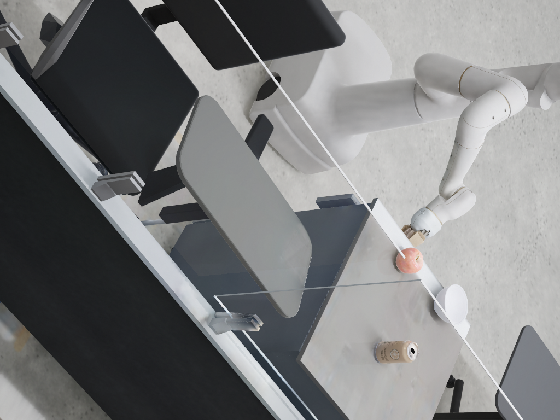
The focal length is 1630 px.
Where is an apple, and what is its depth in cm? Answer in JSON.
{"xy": [413, 256], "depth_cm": 490.7}
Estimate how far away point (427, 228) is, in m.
5.171
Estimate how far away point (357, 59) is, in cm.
585.4
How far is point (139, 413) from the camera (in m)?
4.941
